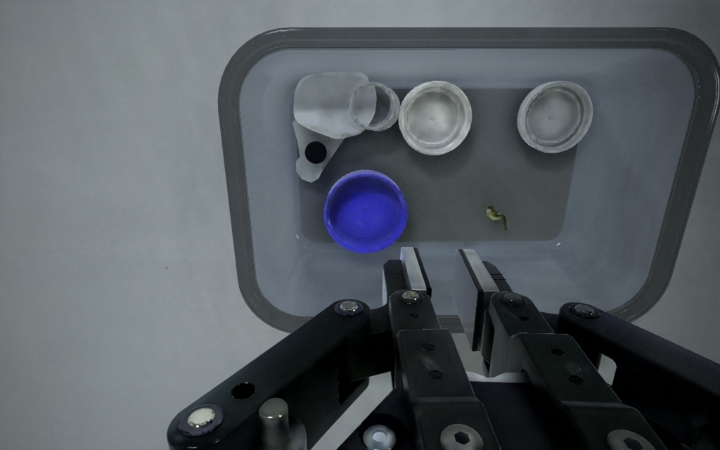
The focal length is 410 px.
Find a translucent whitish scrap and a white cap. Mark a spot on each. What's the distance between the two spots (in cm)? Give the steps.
Translucent whitish scrap: pixel (356, 103), depth ~ 18.5 cm
White cap: pixel (440, 107), depth ~ 18.9 cm
Gap in the image plane ~ 3.9 cm
Depth gap = 18.9 - 18.5 = 0.4 cm
Straight-line distance = sqrt(gap in the image plane**2 + depth gap**2) = sqrt(3.9**2 + 0.4**2) = 3.9 cm
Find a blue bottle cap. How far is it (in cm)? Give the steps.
Position in the image: (368, 214)
Edge pixels: (324, 211), (407, 211)
Size in pixels = 407 - 324 = 83 px
Physical size ~ 4.0 cm
Depth = focal length * physical size / size in pixels = 410 * 4.0 / 83 = 19.8 cm
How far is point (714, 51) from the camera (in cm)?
18.7
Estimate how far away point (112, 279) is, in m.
0.22
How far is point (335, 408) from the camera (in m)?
0.10
